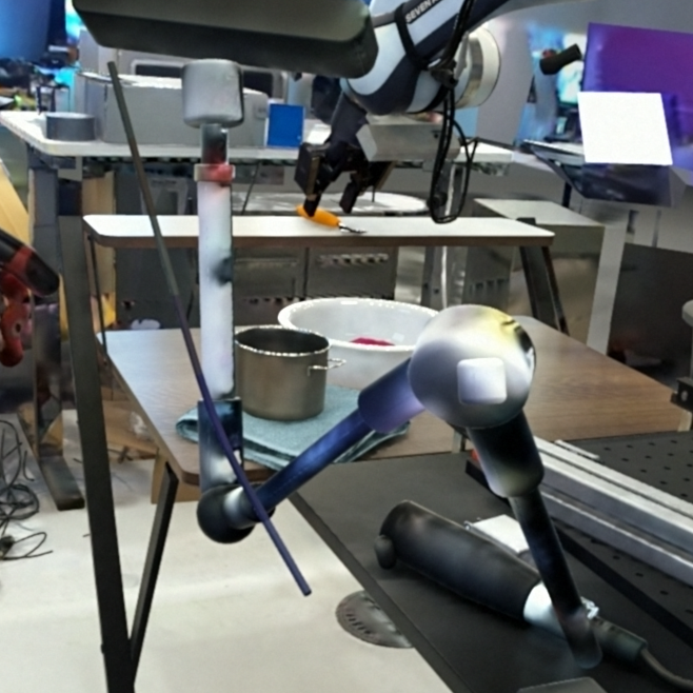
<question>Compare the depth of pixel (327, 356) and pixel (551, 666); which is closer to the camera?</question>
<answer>pixel (551, 666)</answer>
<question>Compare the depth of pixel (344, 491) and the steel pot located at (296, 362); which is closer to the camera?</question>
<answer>pixel (344, 491)</answer>
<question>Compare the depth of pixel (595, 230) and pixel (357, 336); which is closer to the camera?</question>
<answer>pixel (357, 336)</answer>
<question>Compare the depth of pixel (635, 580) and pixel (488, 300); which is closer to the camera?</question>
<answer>pixel (635, 580)</answer>
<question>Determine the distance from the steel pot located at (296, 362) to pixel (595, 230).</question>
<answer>About 84.1 in apart.</answer>
